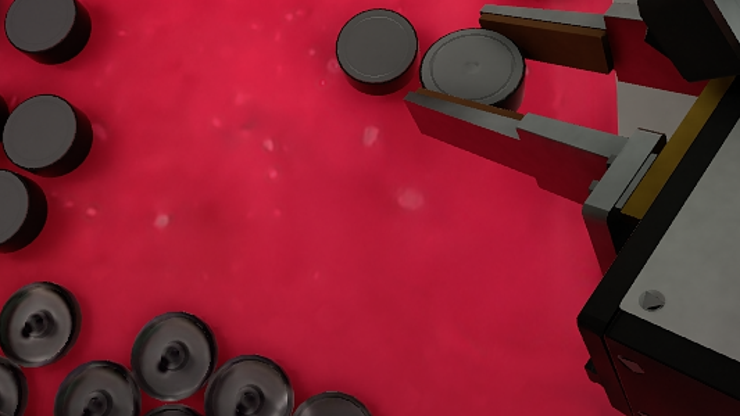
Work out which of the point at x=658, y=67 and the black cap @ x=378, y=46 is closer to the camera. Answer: the point at x=658, y=67
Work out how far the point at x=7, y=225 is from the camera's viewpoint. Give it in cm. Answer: approx. 27.7 cm
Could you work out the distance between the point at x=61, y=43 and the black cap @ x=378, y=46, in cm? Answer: approx. 14.1 cm
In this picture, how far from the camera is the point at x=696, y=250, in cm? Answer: approx. 12.3 cm
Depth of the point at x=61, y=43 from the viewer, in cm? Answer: approx. 29.5 cm
